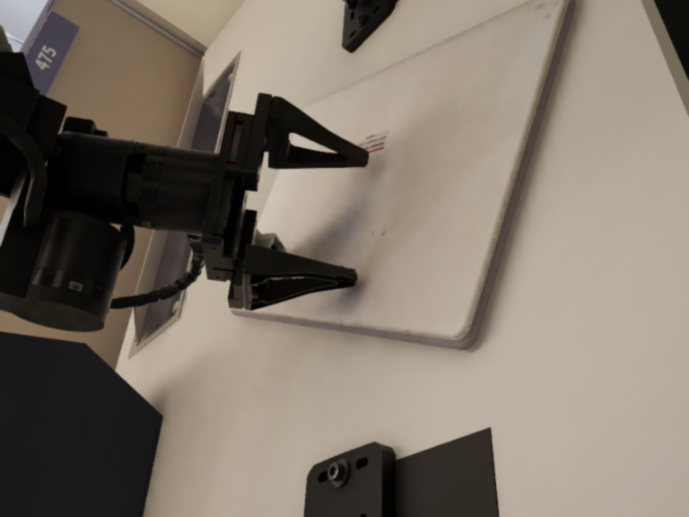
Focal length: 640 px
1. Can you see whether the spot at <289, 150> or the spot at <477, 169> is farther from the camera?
The spot at <289, 150>.
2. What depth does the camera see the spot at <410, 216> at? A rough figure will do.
16 in.
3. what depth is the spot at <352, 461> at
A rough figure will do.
14 in.
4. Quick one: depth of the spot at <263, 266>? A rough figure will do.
15 in.
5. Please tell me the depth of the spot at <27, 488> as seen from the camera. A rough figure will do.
21 in.
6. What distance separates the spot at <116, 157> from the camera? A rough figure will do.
16 in.
